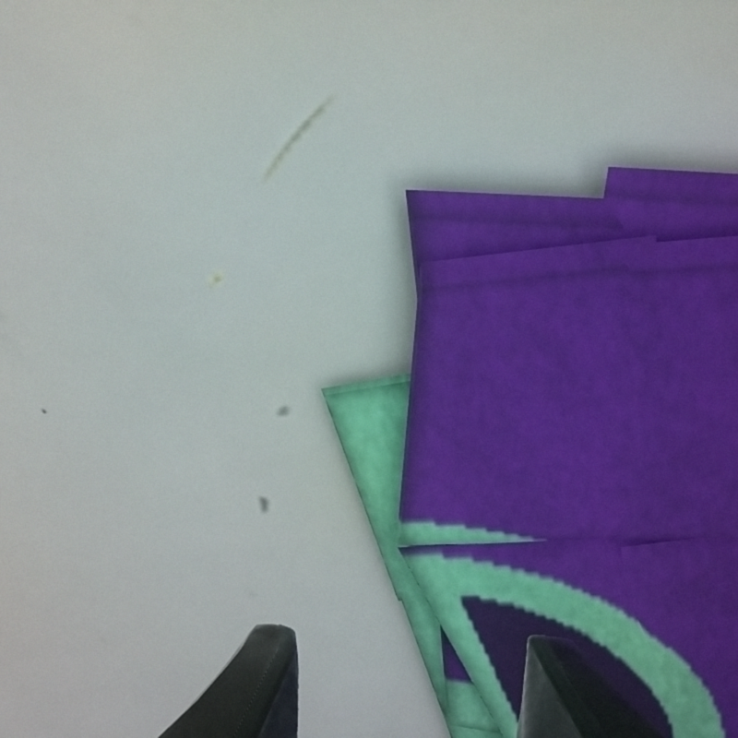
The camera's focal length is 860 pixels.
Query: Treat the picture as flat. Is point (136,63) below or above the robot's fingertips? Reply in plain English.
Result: In the picture, point (136,63) is above the robot's fingertips.
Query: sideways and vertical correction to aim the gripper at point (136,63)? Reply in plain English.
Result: You'd go 6.5 cm to the left and 8.7 cm up.
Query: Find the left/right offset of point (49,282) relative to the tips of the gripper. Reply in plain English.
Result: Best guess: 10.0 cm to the left.
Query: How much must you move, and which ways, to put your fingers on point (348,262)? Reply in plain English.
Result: 1.5 cm to the left, 3.9 cm up and 11.7 cm forward, relative to the hand.
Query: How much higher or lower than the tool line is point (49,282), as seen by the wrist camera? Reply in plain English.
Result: About 3.0 cm up.
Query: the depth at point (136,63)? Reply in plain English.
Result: Close to 20.4 cm.
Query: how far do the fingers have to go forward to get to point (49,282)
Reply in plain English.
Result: About 13.1 cm along the axis.
